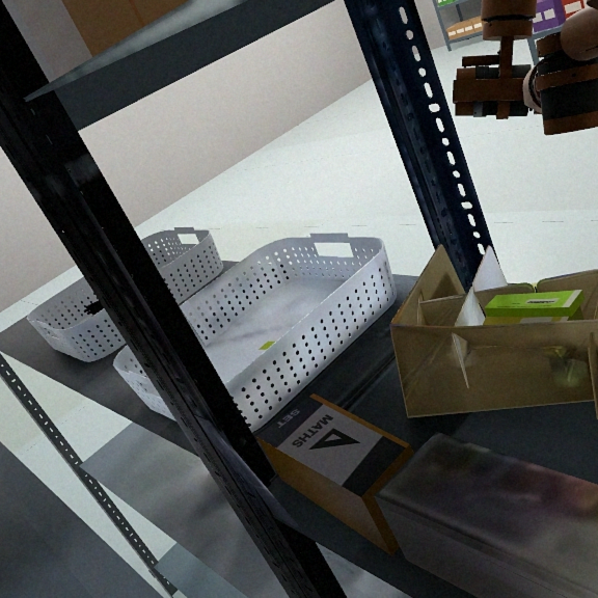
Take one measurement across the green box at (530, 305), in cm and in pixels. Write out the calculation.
Real span ≈ 8.2 cm
Opposite edges: (484, 308), (582, 302)
Span in the image = √((582 − 484)² + (308 − 302)²) = 98 px
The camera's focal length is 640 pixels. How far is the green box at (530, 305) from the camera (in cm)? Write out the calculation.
Distance from the camera = focal length × real span / span in the image = 640 × 8.2 / 98 = 53.6 cm
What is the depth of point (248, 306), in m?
0.97
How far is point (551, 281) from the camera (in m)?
0.57
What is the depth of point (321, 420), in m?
0.56
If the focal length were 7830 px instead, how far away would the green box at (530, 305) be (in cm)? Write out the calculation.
Distance from the camera = focal length × real span / span in the image = 7830 × 8.2 / 98 = 655.2 cm
